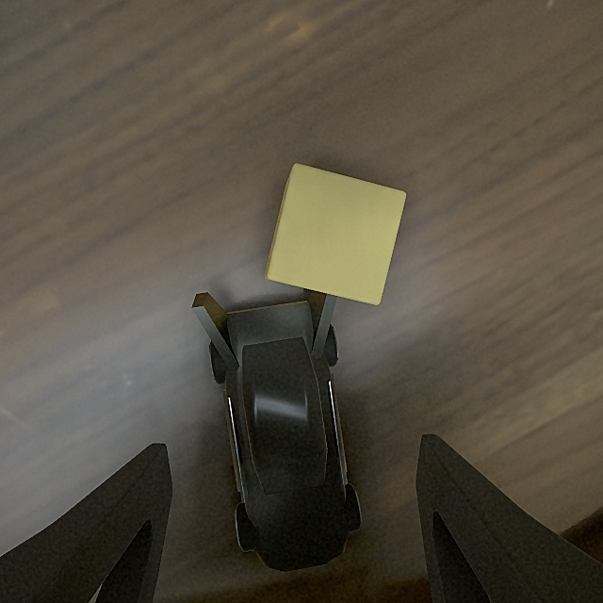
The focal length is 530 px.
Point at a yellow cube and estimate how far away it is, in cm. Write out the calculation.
Position in the image: (327, 242)
Endpoints: (277, 219), (393, 248)
Size in pixels = √((393 − 277)² + (248 − 219)²) = 120 px
True size ≈ 2.6 cm
Depth = focal length × true size ÷ size in pixels = 530 × 2.6 ÷ 120 = 11.5 cm
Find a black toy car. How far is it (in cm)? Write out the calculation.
Position in the image: (277, 478)
Endpoints: (264, 306), (294, 569)
Size in pixels = √((294 − 264)² + (569 − 306)²) = 265 px
True size ≈ 6.7 cm
Depth = focal length × true size ÷ size in pixels = 530 × 6.7 ÷ 265 = 13.4 cm
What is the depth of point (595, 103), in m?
0.145
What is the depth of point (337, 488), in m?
0.131
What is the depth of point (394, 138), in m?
0.141
